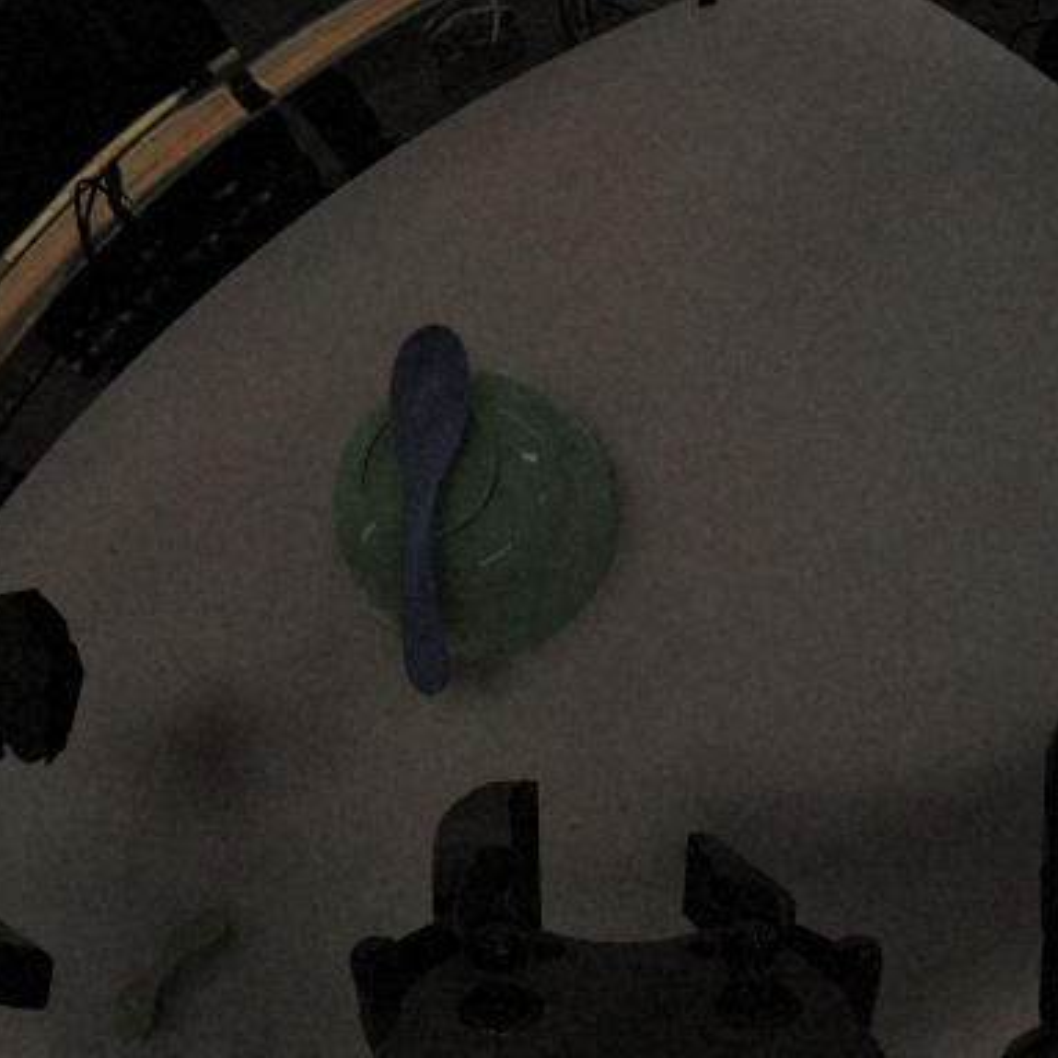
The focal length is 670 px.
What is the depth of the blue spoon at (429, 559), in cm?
28.9
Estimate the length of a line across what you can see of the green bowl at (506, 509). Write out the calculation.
Real size ≈ 12.7 cm
Edge pixels: (529, 381), (529, 648)
Size in pixels = 648 - 381 = 267 px
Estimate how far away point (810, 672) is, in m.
0.31
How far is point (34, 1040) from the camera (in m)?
0.29
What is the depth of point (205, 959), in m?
0.30
